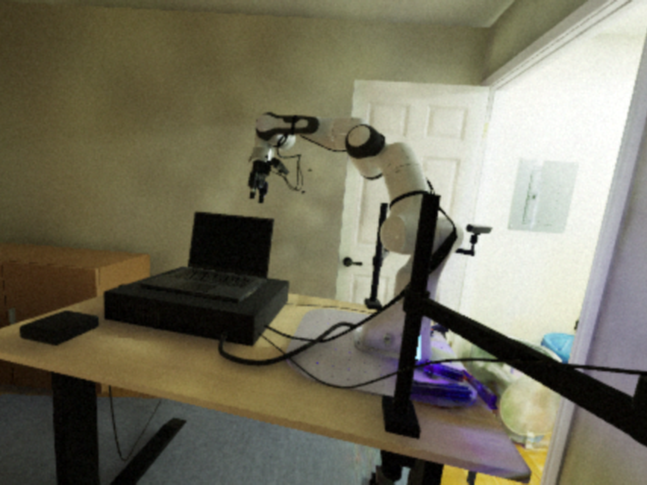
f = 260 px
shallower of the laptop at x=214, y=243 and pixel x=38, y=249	The laptop at x=214, y=243.
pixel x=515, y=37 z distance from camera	4.6 feet.
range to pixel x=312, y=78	5.5 feet.
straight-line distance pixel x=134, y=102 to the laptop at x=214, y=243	4.8 feet.
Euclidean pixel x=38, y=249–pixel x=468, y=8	10.3 feet.
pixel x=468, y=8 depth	5.0 feet.
